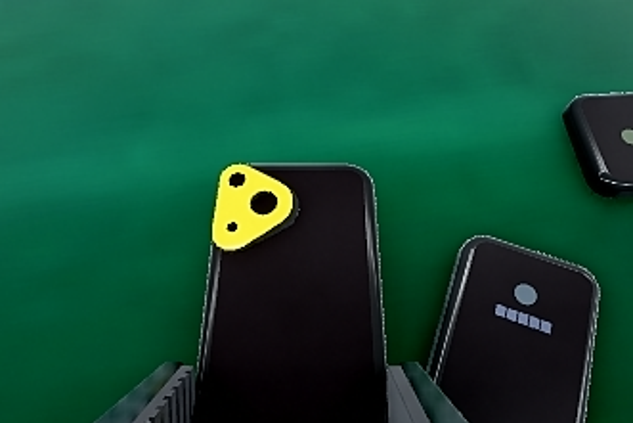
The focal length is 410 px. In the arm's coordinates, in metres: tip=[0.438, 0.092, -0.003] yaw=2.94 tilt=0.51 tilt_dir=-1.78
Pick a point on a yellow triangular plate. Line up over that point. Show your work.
Yellow triangular plate: at (230, 207)
Where the gripper would land: (297, 407)
Gap right in the picture ≈ -0.019 m
Gap up in the picture ≈ 0.051 m
Picture right, in the arm's axes = (cos(yaw), sin(yaw)) = (cos(2.94), sin(2.94)) = (-0.980, 0.200)
Picture up, in the arm's axes = (-sin(yaw), cos(yaw)) = (-0.200, -0.980)
Move = gap right × picture right + gap up × picture up = -0.019 × (-0.980, 0.200) + 0.051 × (-0.200, -0.980) = (0.008, -0.054) m
Goal = tip + move = (0.438, 0.092) + (0.008, -0.054) = (0.446, 0.038) m
Length of the move = √(0.008² + (-0.054)²) = 0.055 m
Lined up already (within 0.02 m)? 0.055 ≥ 0.02, so no
